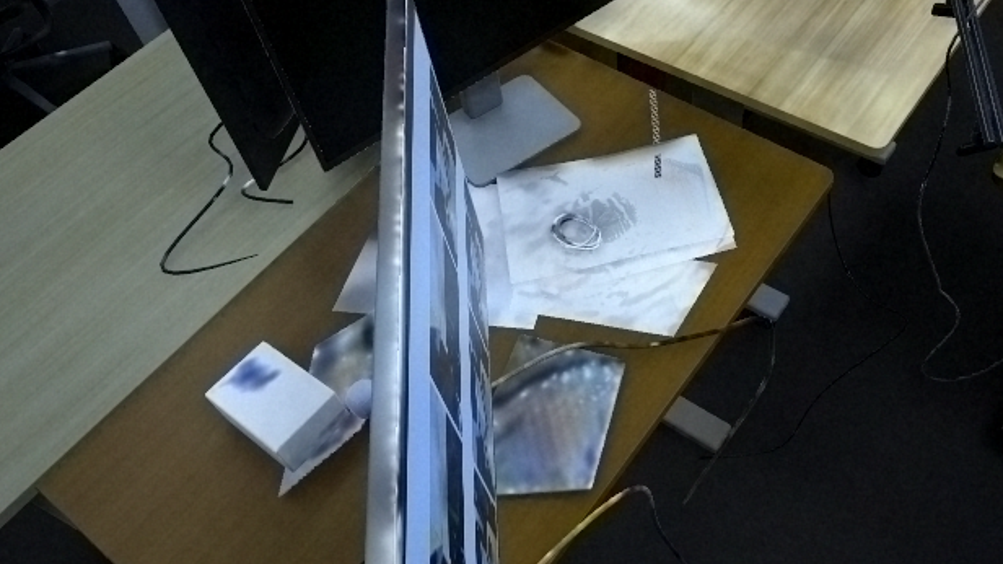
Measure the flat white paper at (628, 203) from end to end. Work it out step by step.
Actual size: about 32.4 cm
Edge pixels: (503, 228), (716, 186)
Size in pixels = sqrt((716 - 503)^2 + (228 - 186)^2) = 217 px
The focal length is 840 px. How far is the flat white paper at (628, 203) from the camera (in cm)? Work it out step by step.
Depth = focal length * actual size / size in pixels = 840 * 32.4 / 217 = 125.4 cm
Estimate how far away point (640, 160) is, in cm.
129.7
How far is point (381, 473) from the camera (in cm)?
49.7
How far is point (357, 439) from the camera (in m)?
1.067
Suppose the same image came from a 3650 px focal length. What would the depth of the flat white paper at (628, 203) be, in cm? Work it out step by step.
Depth = focal length * actual size / size in pixels = 3650 * 32.4 / 217 = 545.0 cm
